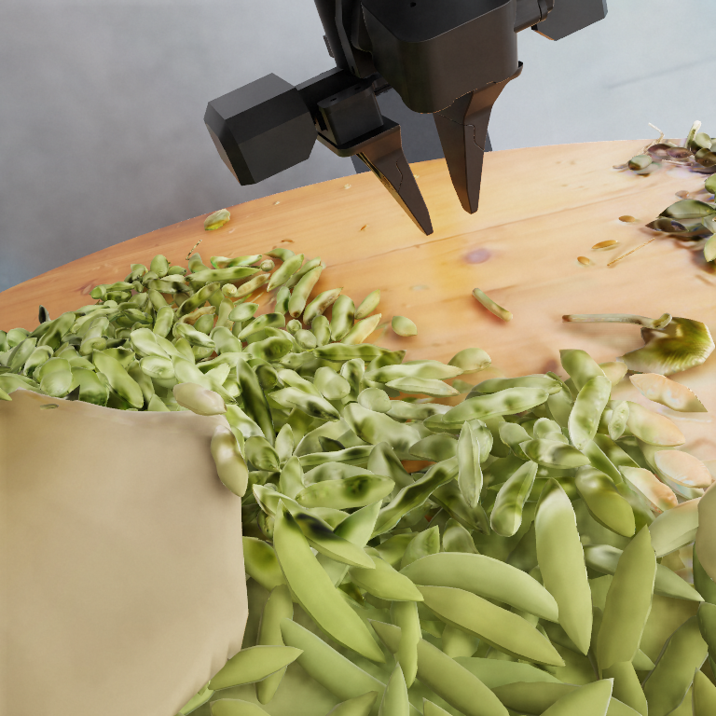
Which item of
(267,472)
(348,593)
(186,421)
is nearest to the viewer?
(348,593)

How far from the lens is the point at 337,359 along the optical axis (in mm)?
392

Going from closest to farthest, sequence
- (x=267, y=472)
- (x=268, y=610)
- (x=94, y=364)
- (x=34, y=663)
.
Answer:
(x=34, y=663)
(x=268, y=610)
(x=267, y=472)
(x=94, y=364)

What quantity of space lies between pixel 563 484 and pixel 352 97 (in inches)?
7.26

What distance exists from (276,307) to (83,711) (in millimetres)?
298

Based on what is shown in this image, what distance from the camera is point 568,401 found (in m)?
0.33

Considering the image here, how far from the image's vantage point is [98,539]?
0.26m

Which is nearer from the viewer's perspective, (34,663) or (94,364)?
(34,663)

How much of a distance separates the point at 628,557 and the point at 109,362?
26.1 centimetres

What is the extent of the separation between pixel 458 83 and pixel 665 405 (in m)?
0.16

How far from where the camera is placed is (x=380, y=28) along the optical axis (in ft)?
0.93

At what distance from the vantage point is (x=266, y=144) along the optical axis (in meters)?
0.32

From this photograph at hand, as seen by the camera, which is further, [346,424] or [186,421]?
[346,424]

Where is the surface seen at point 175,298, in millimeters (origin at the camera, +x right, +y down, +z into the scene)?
(-127, -41, 527)

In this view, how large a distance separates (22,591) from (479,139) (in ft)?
0.91

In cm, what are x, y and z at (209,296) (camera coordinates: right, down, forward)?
(-9.8, -4.1, 50.0)

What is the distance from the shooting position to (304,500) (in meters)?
0.30

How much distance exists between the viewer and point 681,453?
0.923 ft

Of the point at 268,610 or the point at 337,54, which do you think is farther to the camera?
the point at 337,54

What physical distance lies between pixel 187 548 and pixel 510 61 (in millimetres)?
215

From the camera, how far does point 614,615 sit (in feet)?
0.78

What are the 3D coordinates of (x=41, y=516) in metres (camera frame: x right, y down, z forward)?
(-0.112, 0.056, 0.268)

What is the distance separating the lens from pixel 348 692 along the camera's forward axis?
0.23m
